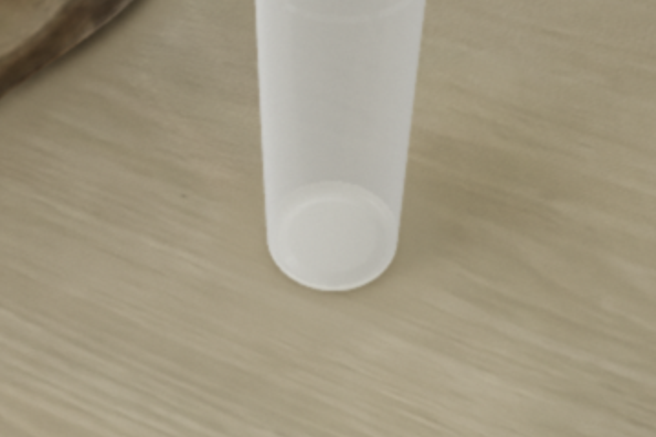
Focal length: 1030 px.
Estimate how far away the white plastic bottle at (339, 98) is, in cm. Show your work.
Physical size: about 4.9 cm
Opposite edges: (259, 97), (412, 100)
Size in the image = sqrt((412 - 259)^2 + (100 - 97)^2) = 153 px
Distance = focal length * physical size / size in the image = 1030 * 4.9 / 153 = 33.0 cm
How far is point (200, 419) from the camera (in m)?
0.362
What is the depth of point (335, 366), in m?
0.375
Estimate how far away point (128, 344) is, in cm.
38.0
